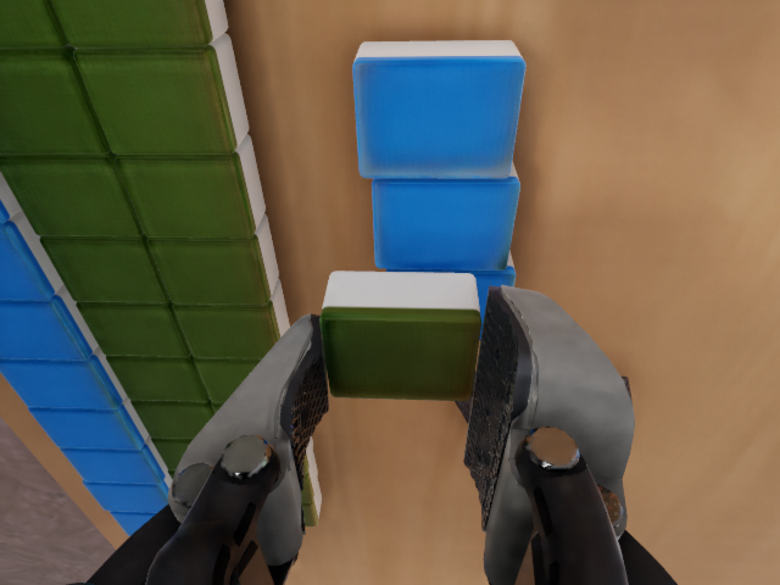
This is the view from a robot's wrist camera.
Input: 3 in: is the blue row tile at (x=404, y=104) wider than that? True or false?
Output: false
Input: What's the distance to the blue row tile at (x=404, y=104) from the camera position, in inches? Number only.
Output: 5.0
